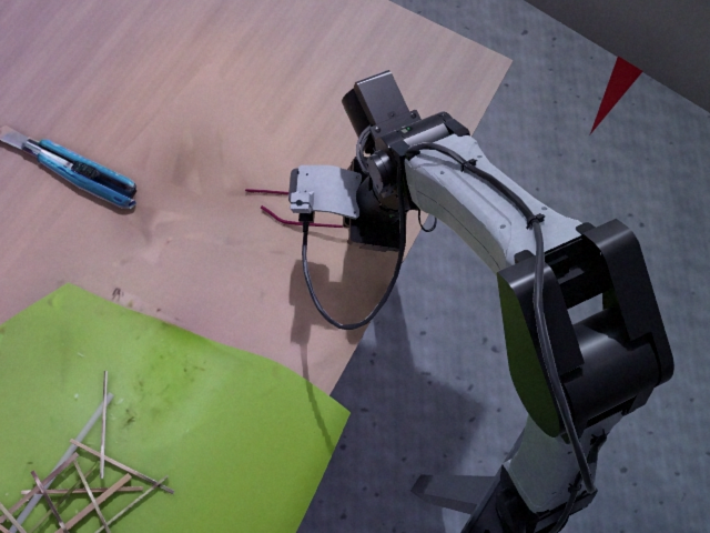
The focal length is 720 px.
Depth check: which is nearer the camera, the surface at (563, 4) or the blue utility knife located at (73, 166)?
blue utility knife located at (73, 166)
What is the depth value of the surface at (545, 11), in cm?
192.7
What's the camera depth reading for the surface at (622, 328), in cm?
48.1
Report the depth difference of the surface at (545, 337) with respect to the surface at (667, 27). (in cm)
-131.6
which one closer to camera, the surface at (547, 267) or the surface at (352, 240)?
surface at (547, 267)
